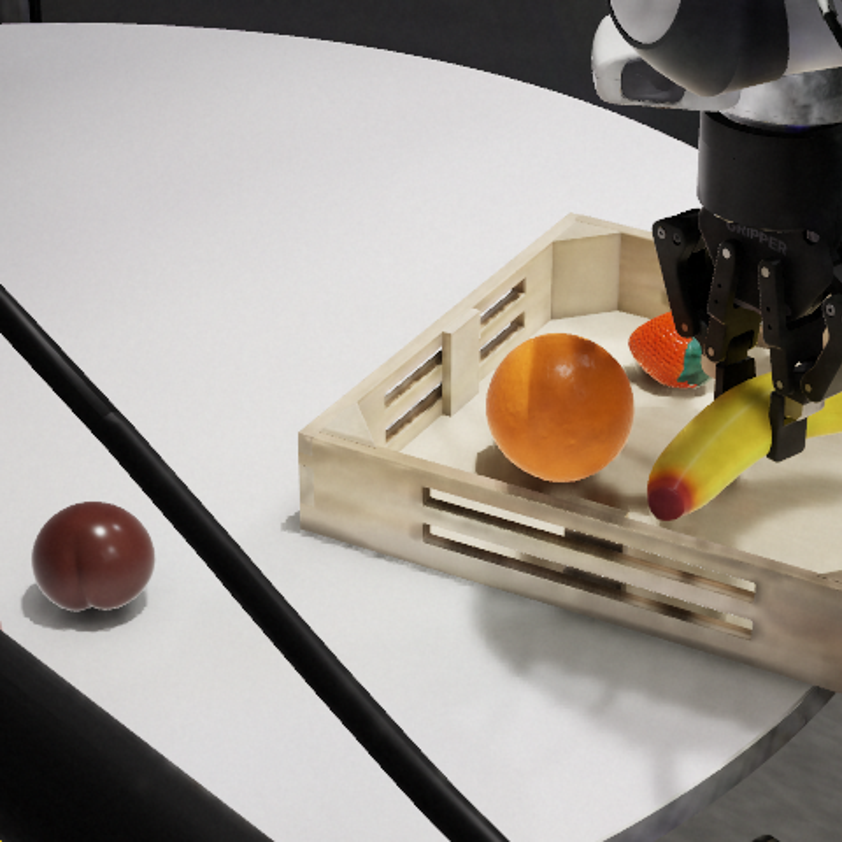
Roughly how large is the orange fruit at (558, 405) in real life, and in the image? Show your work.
Real size: about 7.3 cm
Edges: (507, 354), (613, 460)
Size in pixels = sqrt((613 - 507)^2 + (460 - 354)^2) = 150 px
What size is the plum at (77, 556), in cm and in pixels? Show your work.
Real size: about 5.4 cm
Edges: (31, 556), (156, 556)
Size in pixels = 156 - 31 = 125 px
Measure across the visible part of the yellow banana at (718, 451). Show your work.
Real size: about 3.5 cm
Edges: (692, 419), (738, 475)
Size in pixels = sqrt((738 - 692)^2 + (475 - 419)^2) = 72 px
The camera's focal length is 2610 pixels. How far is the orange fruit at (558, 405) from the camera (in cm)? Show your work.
Distance = focal length * real size / size in pixels = 2610 * 7.3 / 150 = 127.0 cm
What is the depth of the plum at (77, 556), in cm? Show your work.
Distance = focal length * real size / size in pixels = 2610 * 5.4 / 125 = 112.8 cm
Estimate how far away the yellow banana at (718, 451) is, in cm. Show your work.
Distance = focal length * real size / size in pixels = 2610 * 3.5 / 72 = 126.9 cm
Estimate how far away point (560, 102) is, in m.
1.716
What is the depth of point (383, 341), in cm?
141.8
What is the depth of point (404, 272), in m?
1.490
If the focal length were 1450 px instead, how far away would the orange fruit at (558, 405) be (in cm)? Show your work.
Distance = focal length * real size / size in pixels = 1450 * 7.3 / 150 = 70.6 cm
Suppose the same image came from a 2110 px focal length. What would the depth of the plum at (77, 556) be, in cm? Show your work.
Distance = focal length * real size / size in pixels = 2110 * 5.4 / 125 = 91.2 cm
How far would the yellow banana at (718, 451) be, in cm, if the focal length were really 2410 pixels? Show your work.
Distance = focal length * real size / size in pixels = 2410 * 3.5 / 72 = 117.2 cm
